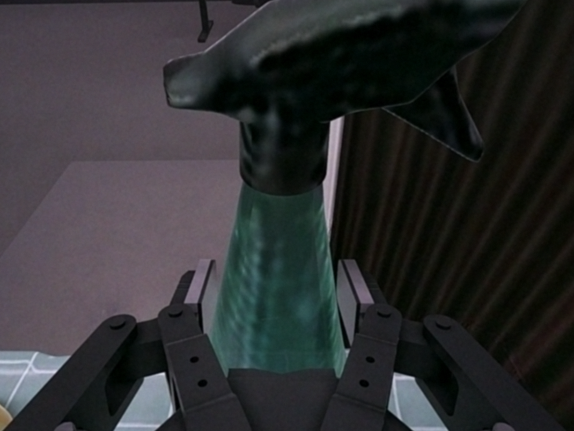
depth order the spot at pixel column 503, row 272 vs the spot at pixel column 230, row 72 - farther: the spot at pixel column 503, row 272
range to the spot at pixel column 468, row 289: 55.5 cm
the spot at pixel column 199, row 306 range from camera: 13.8 cm
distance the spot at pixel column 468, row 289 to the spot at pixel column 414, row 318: 14.0 cm
